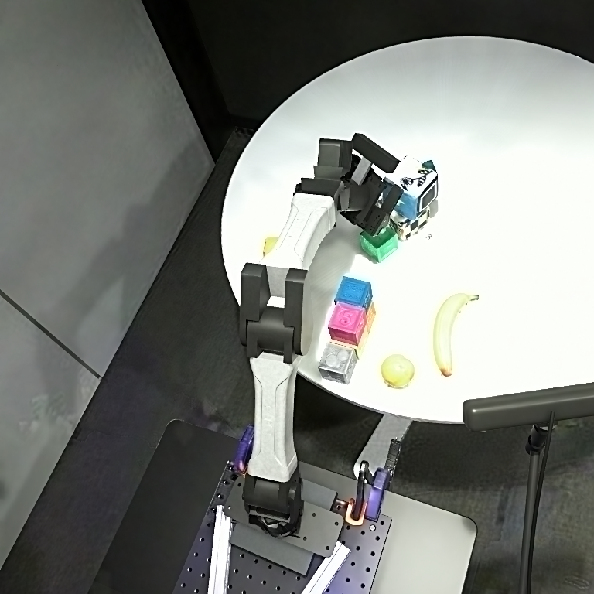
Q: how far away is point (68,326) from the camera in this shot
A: ~1.97 meters.
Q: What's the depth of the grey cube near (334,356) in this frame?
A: ~1.23 meters.
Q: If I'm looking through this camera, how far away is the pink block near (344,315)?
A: ~1.21 meters.
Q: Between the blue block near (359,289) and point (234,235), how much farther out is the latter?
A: ~0.25 meters.
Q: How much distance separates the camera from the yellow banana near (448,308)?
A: ~1.25 meters.
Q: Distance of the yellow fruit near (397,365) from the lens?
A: ~1.20 meters.
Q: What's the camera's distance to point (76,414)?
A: ~2.10 meters.
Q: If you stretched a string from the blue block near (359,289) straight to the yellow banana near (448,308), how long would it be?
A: ~0.18 meters.
